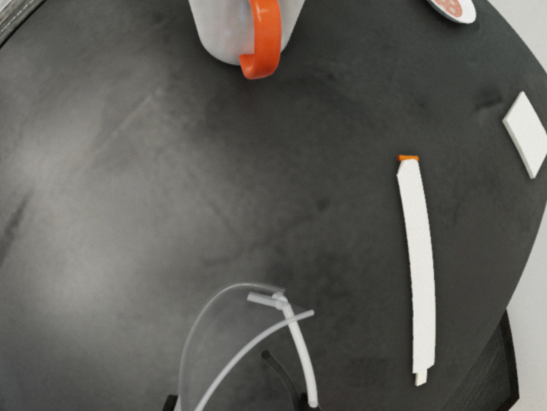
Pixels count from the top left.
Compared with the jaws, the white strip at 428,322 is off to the right.
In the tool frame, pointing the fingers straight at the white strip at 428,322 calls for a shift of 164 mm right and 13 mm up.
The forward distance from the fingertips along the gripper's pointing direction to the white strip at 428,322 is 60 mm.
